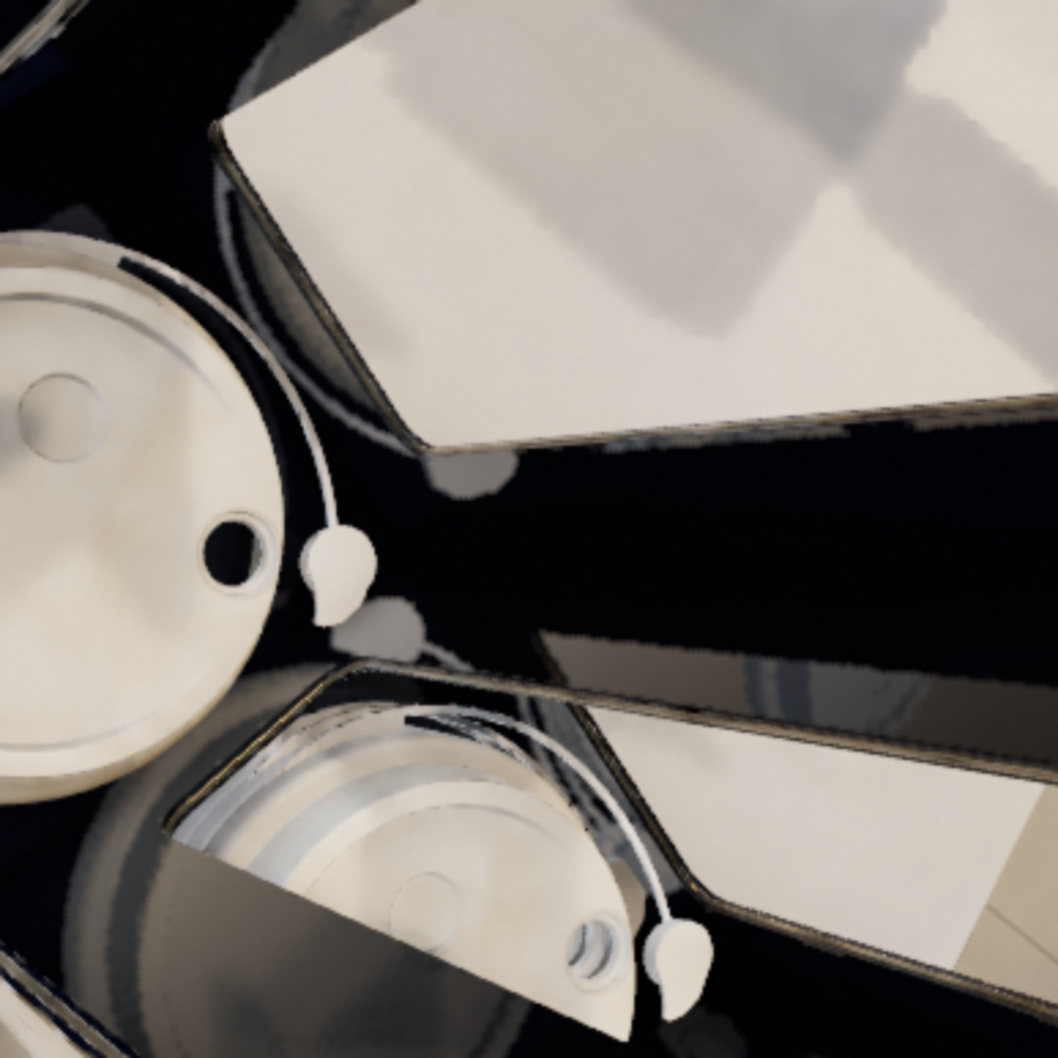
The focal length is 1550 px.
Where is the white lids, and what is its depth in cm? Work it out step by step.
Position in the image: (460, 884)
Edge pixels: (292, 755), (710, 944)
Apparent size = √((710 − 292)² + (944 − 755)²) = 459 px
Actual size ≈ 8.4 cm
Distance = focal length × actual size / apparent size = 1550 × 8.4 / 459 = 28.4 cm
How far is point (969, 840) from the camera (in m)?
0.358
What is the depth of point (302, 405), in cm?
27.0
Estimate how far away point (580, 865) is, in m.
0.270
